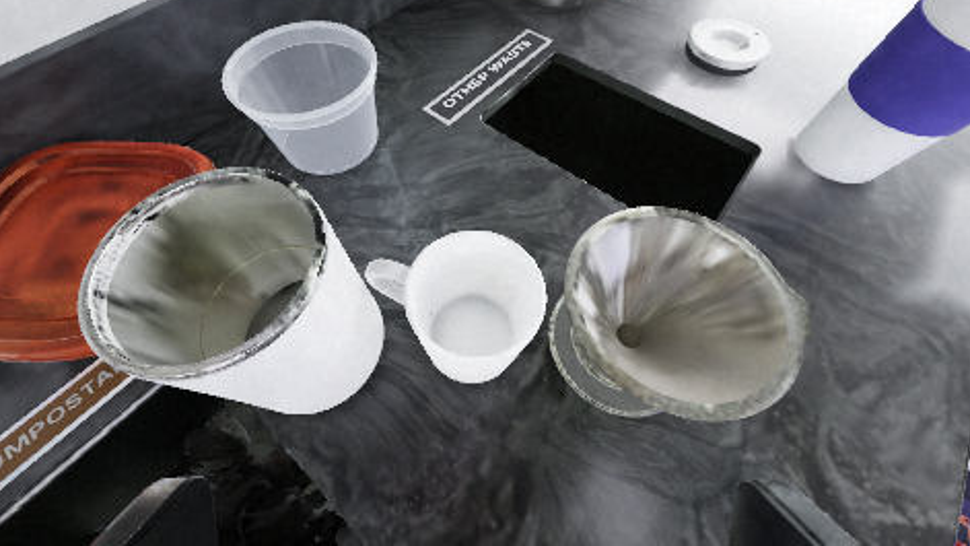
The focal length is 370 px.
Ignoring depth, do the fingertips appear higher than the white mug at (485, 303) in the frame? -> nope
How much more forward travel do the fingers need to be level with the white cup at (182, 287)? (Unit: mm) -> about 116 millimeters
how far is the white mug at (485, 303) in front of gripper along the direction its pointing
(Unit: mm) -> about 189 millimeters
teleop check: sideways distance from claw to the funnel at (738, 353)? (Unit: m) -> right 0.139 meters
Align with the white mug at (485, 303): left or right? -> right
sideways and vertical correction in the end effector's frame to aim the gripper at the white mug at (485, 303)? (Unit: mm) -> right 16 millimeters, down 27 millimeters
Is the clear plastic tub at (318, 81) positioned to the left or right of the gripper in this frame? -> left
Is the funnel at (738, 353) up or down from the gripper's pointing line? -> down
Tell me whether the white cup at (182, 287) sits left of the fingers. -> yep
